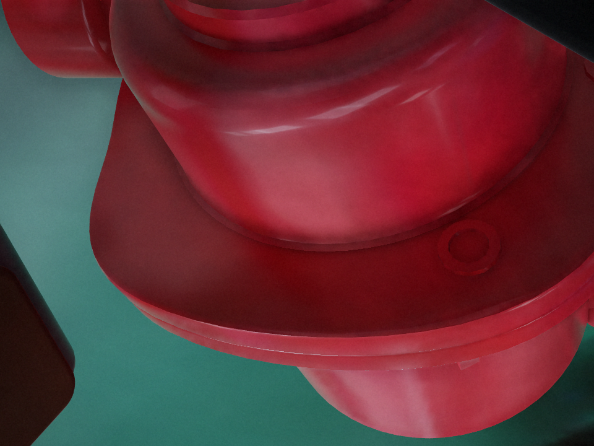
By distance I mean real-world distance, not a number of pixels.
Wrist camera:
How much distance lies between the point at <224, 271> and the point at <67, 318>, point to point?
Around 11.3 centimeters.
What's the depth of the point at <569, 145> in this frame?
Around 6.4 centimeters.
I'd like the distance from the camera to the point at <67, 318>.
17.0 centimeters, roughly.
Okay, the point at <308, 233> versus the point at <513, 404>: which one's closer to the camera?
The point at <308, 233>, it seems.
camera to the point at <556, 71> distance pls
It's 6.4 centimeters away.
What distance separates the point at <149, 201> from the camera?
Roughly 7.5 centimeters.
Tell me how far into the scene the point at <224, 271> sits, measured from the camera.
I'd say 6.8 centimeters.
